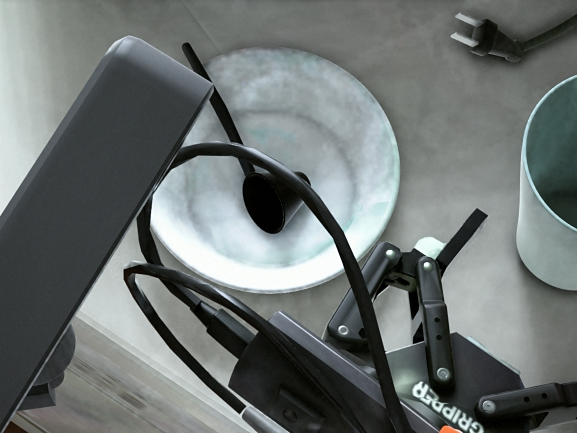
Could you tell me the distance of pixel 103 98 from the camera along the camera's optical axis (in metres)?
0.458

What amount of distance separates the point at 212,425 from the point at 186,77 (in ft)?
1.354

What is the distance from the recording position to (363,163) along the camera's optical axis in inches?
33.64

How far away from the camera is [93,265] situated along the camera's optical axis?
448 mm

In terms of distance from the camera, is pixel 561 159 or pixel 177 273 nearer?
pixel 177 273

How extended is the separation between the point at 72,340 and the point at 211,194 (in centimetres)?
36.0

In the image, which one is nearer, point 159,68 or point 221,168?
point 159,68

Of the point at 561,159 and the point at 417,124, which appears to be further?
the point at 417,124

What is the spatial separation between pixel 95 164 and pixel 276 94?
420mm

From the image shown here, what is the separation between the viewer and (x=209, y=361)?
83.2cm

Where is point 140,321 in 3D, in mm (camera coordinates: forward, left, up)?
(839, 80, -57)

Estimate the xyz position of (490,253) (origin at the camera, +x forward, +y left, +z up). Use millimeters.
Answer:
(854, -111, -20)

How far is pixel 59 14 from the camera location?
2.949ft

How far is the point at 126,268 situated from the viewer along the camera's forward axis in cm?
66.5

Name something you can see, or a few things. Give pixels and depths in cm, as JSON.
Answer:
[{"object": "unplugged power cable", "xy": [480, 41], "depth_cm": 87.3}]

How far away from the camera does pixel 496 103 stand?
0.884m

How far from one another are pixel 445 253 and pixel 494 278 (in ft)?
0.333

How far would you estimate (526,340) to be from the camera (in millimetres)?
838
